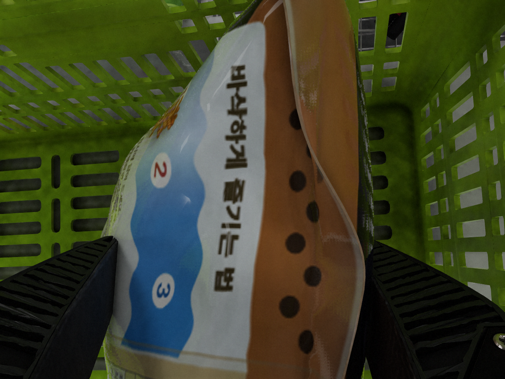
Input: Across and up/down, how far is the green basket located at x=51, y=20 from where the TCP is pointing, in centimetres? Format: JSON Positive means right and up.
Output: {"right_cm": -7.3, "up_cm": 5.3}
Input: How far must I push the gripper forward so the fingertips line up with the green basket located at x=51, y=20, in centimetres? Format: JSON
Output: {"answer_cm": 6.7}
